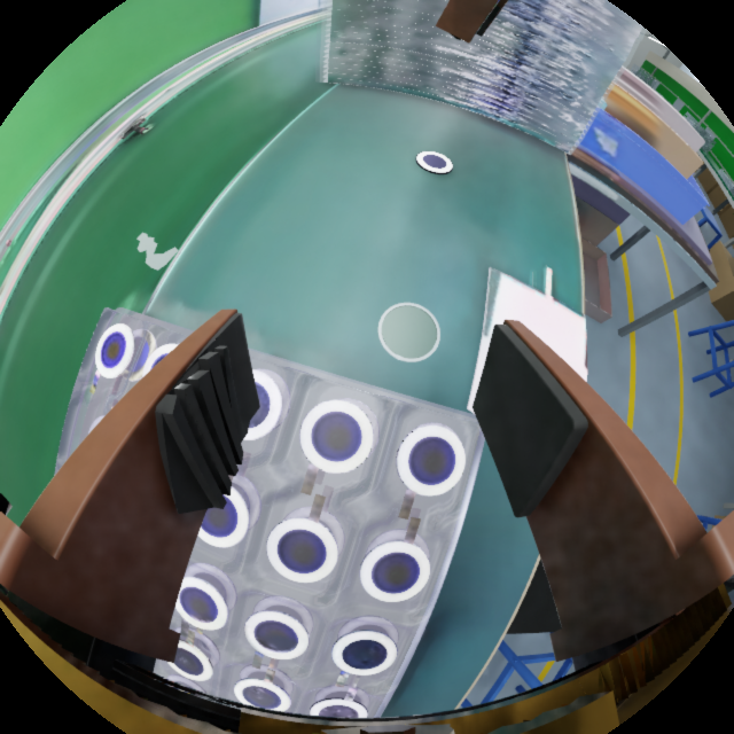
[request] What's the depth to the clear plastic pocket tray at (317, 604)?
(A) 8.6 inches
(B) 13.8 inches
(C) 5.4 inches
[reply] (C)
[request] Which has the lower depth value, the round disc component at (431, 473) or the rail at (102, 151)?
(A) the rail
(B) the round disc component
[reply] (B)
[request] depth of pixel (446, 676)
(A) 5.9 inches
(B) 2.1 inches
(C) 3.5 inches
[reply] (A)
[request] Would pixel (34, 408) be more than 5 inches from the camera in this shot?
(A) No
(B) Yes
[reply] (B)
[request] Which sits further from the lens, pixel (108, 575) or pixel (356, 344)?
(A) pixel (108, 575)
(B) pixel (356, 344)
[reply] (B)
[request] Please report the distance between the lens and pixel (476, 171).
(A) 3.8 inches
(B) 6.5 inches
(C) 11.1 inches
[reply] (C)
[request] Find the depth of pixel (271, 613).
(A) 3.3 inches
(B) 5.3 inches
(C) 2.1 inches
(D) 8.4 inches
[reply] (B)
